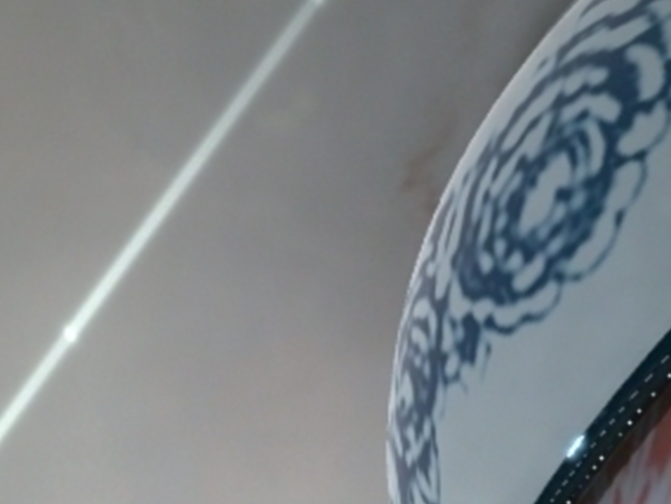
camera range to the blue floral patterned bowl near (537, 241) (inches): 4
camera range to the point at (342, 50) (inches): 5
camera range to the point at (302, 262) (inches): 6
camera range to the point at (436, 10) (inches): 5
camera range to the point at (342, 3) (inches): 5
